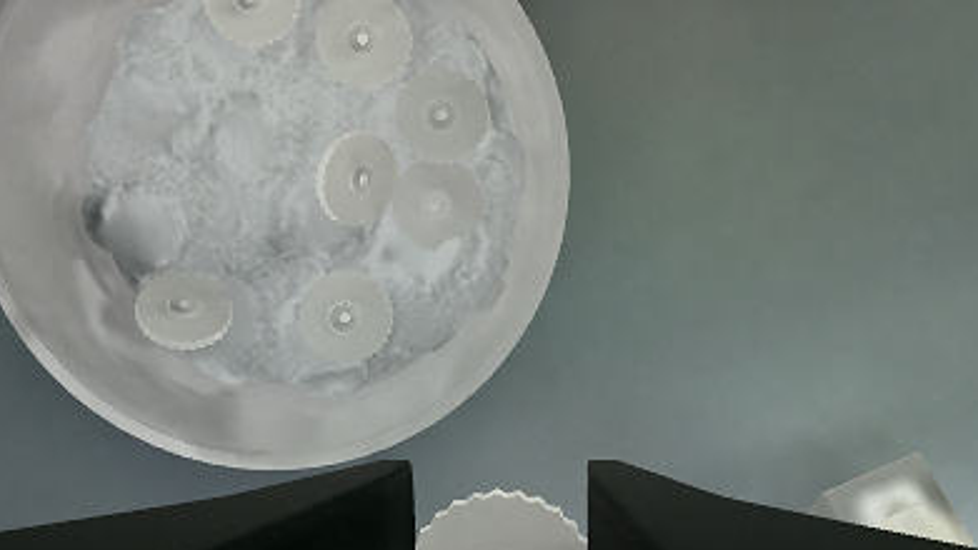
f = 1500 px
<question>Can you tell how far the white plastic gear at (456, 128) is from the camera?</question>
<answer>250 mm</answer>
